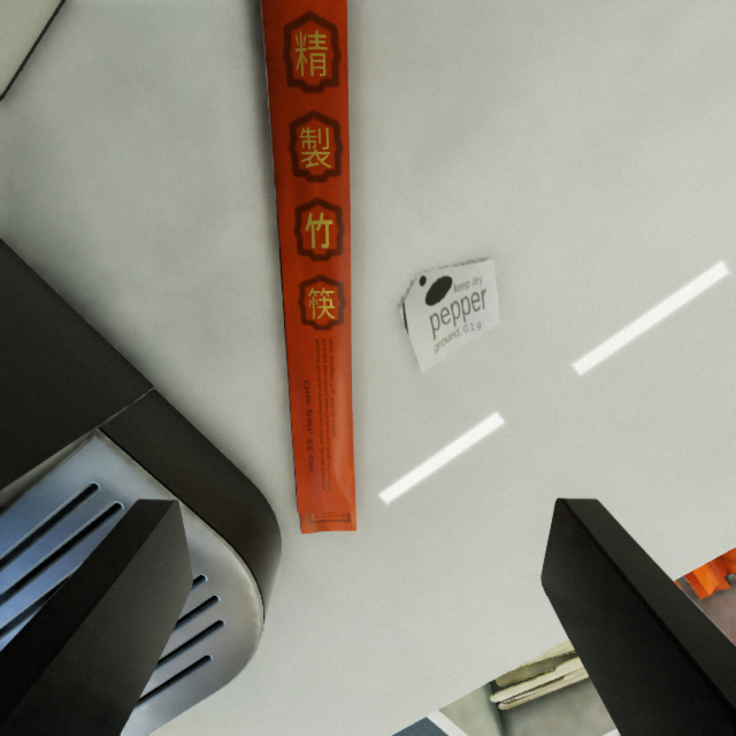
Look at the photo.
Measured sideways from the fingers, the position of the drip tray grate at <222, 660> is 62 millimetres to the left.
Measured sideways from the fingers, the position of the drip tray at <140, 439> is 85 millimetres to the left.
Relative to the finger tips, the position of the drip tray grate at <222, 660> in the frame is lower.
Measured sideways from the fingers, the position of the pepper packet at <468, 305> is 41 millimetres to the right.
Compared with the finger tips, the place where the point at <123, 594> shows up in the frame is lower.
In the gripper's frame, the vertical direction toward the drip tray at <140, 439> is down.
